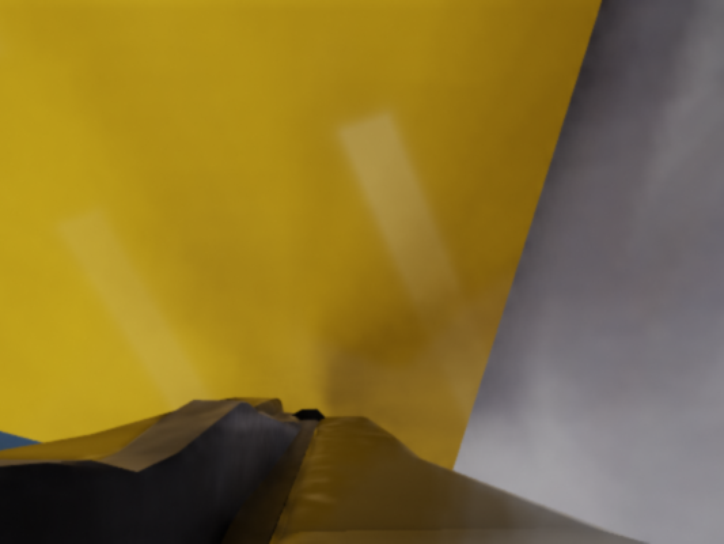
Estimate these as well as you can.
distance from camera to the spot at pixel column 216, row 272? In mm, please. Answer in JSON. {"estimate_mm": 98}
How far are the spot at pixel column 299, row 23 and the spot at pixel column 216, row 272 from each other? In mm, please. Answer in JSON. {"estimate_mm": 30}
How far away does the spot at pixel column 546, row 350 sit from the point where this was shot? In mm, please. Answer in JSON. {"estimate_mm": 128}
